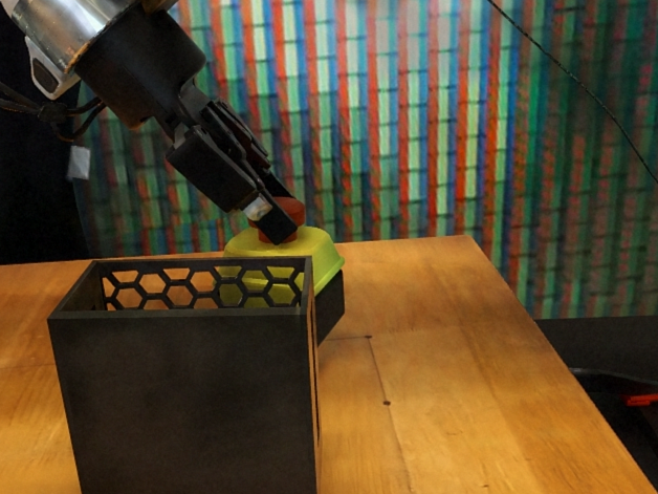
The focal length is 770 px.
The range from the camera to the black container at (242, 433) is 41.2 cm.
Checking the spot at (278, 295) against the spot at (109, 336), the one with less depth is the spot at (109, 336).
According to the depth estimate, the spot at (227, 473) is 42.2 cm from the camera.
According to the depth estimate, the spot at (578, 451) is 49.0 cm from the camera.
